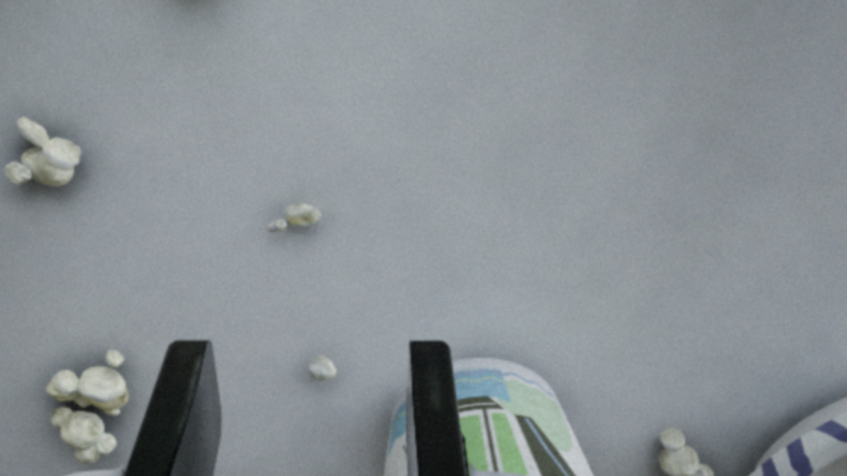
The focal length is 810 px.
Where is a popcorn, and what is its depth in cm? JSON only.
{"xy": [687, 464], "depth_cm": 28.3}
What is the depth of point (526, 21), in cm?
21.4
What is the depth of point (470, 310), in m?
0.26
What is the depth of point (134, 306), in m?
0.26
